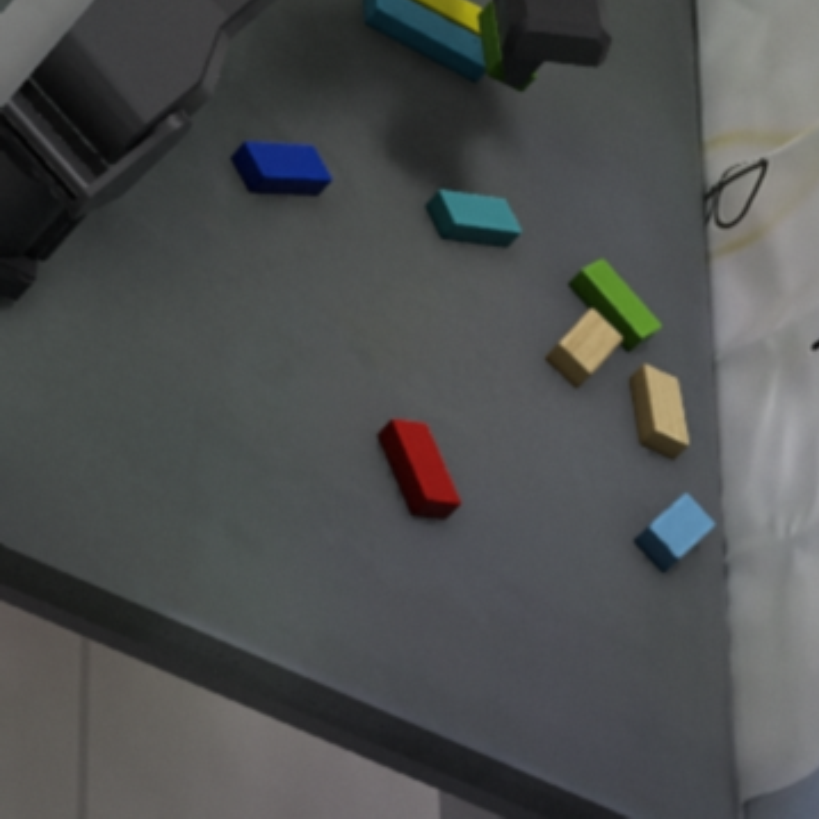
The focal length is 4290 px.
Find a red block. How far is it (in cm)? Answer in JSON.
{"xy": [416, 455], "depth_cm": 231.3}
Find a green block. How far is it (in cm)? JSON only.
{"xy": [603, 295], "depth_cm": 254.8}
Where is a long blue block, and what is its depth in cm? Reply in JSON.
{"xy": [391, 19], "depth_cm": 259.1}
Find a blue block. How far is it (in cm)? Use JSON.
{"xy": [263, 176], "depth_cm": 238.8}
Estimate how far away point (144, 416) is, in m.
2.204
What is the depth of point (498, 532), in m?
2.347
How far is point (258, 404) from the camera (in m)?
2.276
